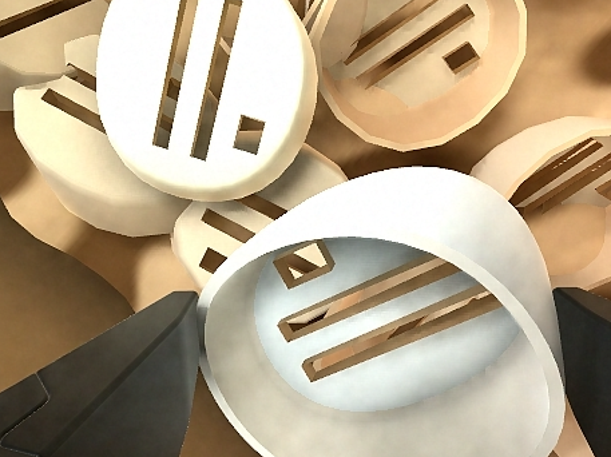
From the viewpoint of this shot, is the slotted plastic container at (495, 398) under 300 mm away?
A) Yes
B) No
A)
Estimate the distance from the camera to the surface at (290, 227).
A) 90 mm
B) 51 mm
A)
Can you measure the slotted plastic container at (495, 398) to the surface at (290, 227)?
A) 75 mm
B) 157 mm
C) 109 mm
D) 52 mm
D)
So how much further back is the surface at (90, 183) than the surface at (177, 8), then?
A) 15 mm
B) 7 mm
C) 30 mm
C)
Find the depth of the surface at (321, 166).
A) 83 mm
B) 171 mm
B)
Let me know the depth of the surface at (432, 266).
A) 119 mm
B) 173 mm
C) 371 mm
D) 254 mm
B)
